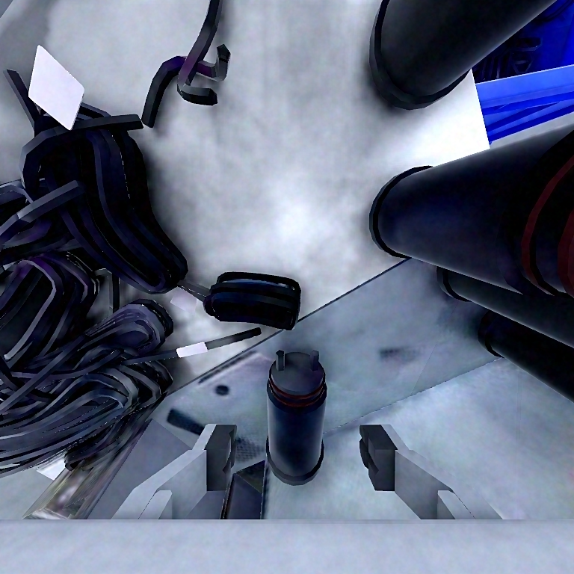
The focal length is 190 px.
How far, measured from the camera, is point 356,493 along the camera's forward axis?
131 millimetres

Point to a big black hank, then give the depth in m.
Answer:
(43, 423), 0.124 m

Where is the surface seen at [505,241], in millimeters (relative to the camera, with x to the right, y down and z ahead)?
(51, -11, 44)

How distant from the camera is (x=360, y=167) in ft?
0.340

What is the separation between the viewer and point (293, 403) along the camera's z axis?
112mm

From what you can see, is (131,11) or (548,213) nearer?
(548,213)

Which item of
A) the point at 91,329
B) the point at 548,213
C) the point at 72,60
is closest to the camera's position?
the point at 548,213

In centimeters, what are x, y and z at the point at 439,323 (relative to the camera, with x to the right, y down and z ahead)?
(11.1, 2.7, 13.8)

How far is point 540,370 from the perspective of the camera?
0.333 ft

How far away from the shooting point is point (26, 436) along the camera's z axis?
14.7 cm

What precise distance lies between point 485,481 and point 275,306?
0.500 ft

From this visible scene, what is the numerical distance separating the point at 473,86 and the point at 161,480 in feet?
0.700

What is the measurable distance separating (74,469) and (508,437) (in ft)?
1.043

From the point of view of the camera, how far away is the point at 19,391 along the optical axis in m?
0.113

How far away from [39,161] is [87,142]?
0.019 metres

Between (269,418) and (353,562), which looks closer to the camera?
(353,562)

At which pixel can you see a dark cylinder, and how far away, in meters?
[303,444], 0.120 meters

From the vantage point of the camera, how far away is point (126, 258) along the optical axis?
0.103 metres

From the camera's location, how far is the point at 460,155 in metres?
0.102
